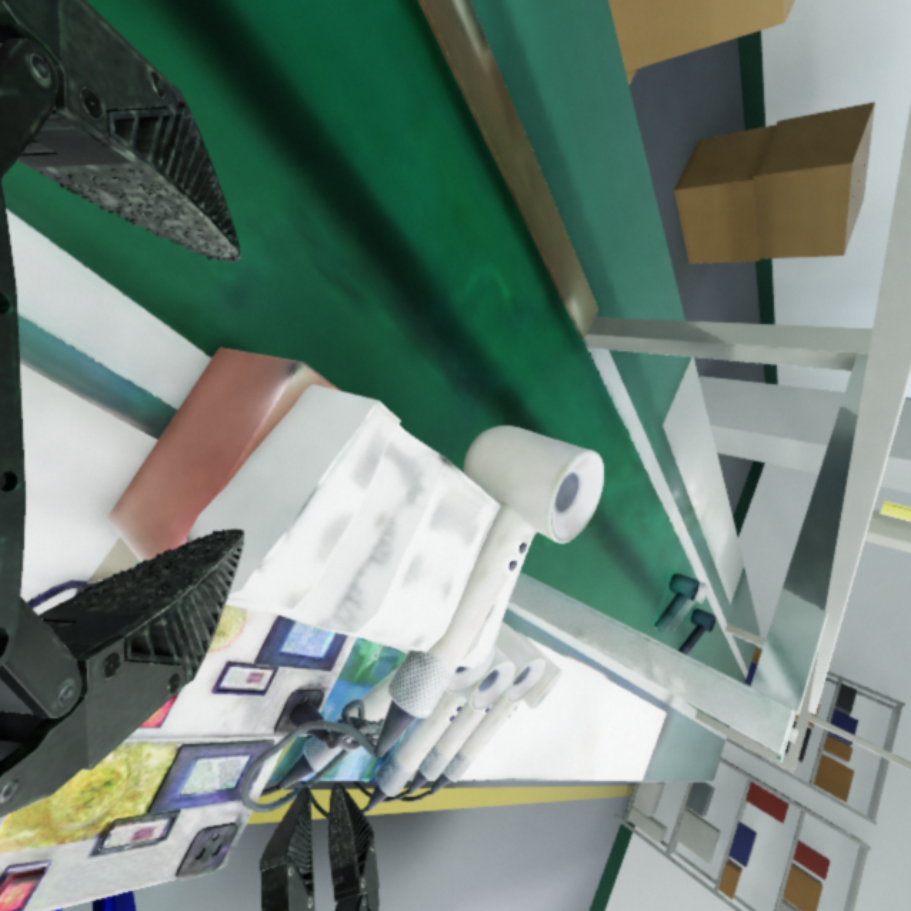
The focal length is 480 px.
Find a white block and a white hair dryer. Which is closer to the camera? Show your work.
White block: pixel (394, 580), depth ≈ 30.6 cm
White hair dryer: pixel (516, 470), depth ≈ 38.6 cm
Comparison: 30.6 < 38.6
Answer: white block
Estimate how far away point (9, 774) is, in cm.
8.2
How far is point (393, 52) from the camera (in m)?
0.47
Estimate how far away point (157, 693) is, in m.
0.12
